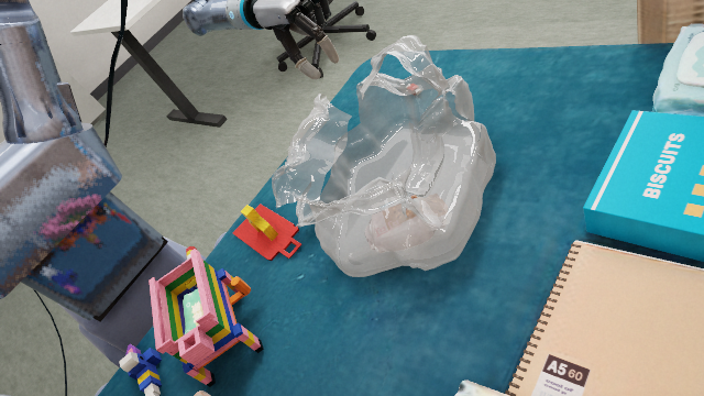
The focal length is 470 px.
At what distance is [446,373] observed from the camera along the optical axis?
519 mm

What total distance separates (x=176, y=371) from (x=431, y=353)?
387 mm

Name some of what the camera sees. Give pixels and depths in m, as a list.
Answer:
- plastic bag [376,208]: 0.546 m
- red slab [264,224]: 0.761 m

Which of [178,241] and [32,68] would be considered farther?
[178,241]

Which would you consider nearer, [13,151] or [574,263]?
[574,263]

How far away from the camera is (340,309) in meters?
0.635

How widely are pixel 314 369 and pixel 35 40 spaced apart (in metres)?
0.608

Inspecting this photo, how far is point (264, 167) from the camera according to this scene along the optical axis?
2.300m

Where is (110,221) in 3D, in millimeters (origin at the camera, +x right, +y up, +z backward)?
(-417, -41, -814)

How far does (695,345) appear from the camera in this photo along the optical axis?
1.400ft

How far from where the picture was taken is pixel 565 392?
0.448 meters

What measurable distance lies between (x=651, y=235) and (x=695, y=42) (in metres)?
0.290

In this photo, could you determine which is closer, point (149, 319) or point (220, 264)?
point (220, 264)

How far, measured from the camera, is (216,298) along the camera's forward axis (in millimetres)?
635

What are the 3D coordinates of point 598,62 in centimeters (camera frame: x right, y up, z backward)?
(38.0, 20.9, -72.3)

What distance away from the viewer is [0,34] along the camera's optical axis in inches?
25.55

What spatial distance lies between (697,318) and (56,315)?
2.557 metres

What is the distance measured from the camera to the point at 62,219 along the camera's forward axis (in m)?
0.727
